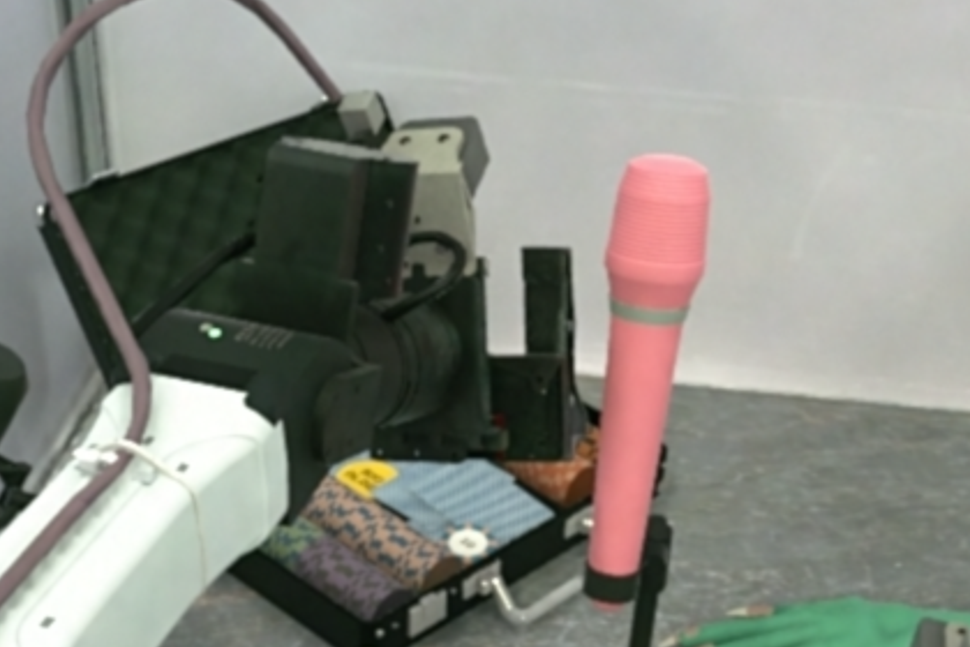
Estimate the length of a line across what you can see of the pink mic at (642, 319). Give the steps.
True span ~ 20.6 cm
Opposite edges: (593, 567), (675, 157)
Span in pixels = sqrt((675 - 593)**2 + (567 - 157)**2) = 418 px
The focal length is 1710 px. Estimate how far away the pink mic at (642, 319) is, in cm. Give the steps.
Distance from the camera = focal length * true span / span in pixels = 1710 * 20.6 / 418 = 84.3 cm
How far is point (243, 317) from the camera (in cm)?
68.1
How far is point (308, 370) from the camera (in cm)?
61.9
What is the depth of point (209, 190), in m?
1.227
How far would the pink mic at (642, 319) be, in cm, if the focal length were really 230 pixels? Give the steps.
Distance from the camera = focal length * true span / span in pixels = 230 * 20.6 / 418 = 11.3 cm
